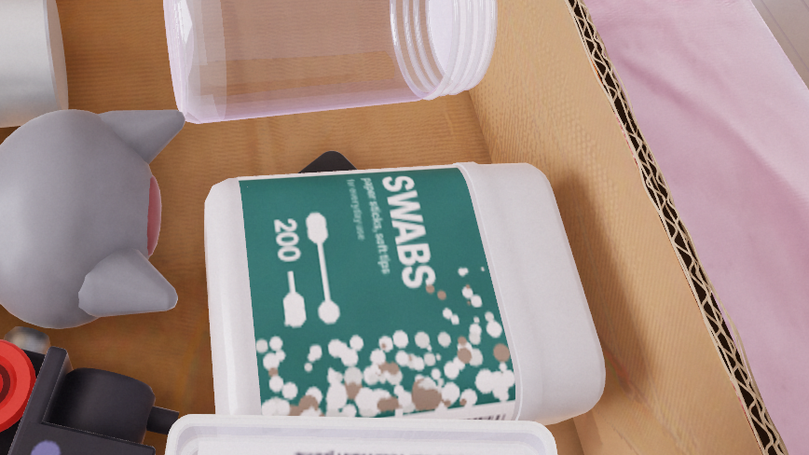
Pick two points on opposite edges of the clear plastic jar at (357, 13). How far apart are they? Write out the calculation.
Real size ≈ 9.2 cm
Endpoints: (166, 31), (496, 1)
Size in the image = √((496 − 166)² + (31 − 1)²) = 331 px
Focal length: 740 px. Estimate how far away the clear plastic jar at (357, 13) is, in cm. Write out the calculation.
Depth = focal length × real size / size in the image = 740 × 9.2 / 331 = 20.6 cm
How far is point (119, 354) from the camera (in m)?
0.19
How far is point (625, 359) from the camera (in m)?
0.18
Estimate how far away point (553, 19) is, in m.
0.20
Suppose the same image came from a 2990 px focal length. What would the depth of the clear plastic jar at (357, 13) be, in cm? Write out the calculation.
Depth = focal length × real size / size in the image = 2990 × 9.2 / 331 = 83.1 cm
